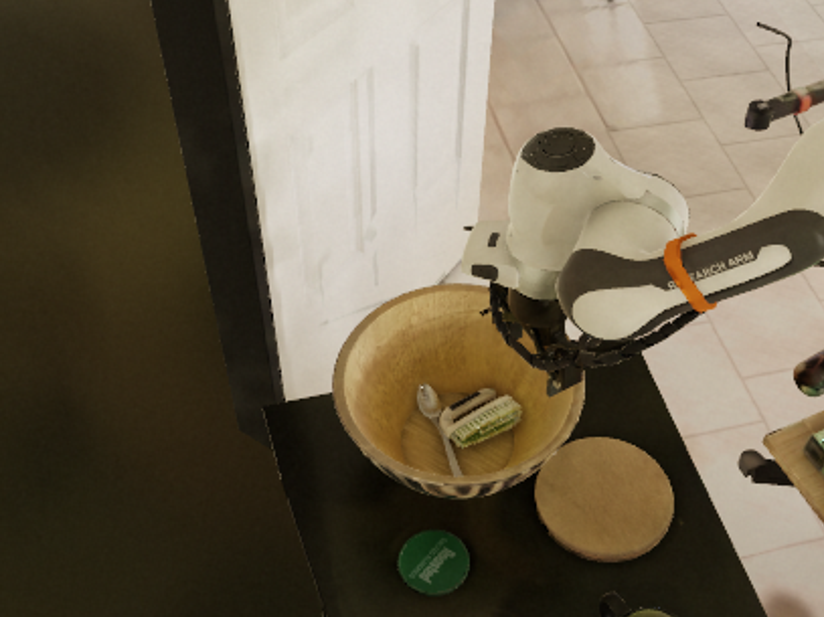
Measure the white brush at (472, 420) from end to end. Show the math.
Actual span ≈ 10.3 cm
Opposite edges: (445, 434), (514, 400)
Span in pixels = √((514 − 445)² + (434 − 400)²) = 77 px
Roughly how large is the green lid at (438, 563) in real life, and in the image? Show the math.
Actual span ≈ 8.6 cm
Opposite edges: (399, 563), (469, 563)
Span in pixels = 469 − 399 = 70 px
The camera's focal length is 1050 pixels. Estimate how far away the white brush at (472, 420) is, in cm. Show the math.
Distance = focal length × actual span ÷ span in pixels = 1050 × 10.3 ÷ 77 = 140.5 cm
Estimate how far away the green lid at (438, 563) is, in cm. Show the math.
Distance = focal length × actual span ÷ span in pixels = 1050 × 8.6 ÷ 70 = 129.0 cm
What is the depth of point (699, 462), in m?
2.311
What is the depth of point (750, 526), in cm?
221.5
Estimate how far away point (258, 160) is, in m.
1.663
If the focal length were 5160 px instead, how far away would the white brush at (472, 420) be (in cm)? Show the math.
Distance = focal length × actual span ÷ span in pixels = 5160 × 10.3 ÷ 77 = 690.2 cm
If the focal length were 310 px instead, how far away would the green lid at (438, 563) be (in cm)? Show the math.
Distance = focal length × actual span ÷ span in pixels = 310 × 8.6 ÷ 70 = 38.1 cm
